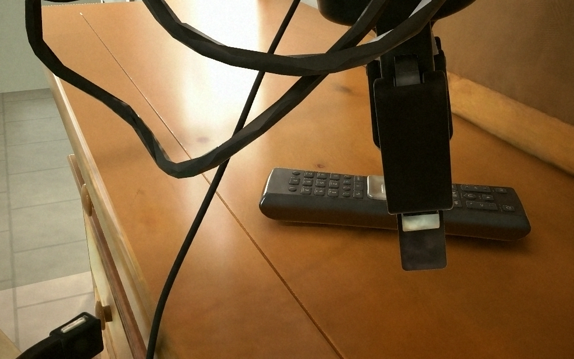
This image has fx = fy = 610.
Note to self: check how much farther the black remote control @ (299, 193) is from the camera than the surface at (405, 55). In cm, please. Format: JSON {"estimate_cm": 17.1}
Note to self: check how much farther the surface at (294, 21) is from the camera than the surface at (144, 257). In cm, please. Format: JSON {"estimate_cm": 64.2}
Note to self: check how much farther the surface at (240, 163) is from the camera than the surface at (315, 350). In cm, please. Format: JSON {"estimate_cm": 20.6}
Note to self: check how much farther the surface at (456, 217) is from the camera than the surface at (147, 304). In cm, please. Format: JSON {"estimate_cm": 5.7}
